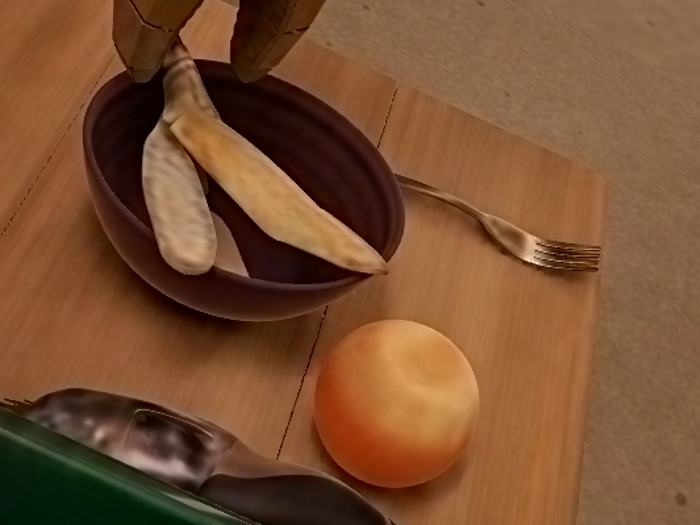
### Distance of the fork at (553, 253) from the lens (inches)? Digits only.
33.3

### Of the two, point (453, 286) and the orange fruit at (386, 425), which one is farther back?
point (453, 286)

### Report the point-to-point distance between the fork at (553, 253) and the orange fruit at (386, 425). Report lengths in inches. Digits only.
9.6

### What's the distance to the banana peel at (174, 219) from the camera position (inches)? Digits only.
25.7

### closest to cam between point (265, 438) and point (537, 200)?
point (265, 438)

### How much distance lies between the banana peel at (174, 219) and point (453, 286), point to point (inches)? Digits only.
7.8

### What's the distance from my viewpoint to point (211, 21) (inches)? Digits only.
35.2

